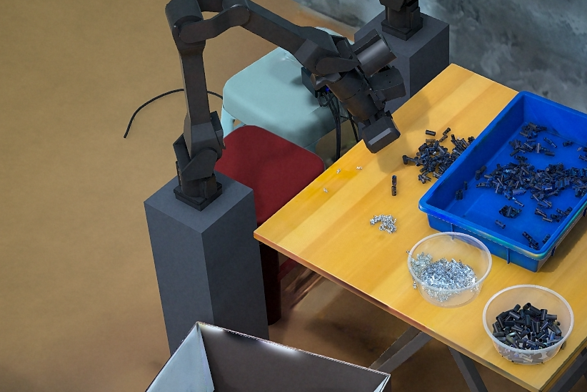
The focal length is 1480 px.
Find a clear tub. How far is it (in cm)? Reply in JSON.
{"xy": [443, 242], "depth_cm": 248.7}
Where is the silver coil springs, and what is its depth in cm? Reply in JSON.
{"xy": [440, 270], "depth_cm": 248.1}
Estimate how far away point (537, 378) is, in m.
2.315
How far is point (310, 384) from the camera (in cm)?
271.9
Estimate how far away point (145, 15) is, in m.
3.933
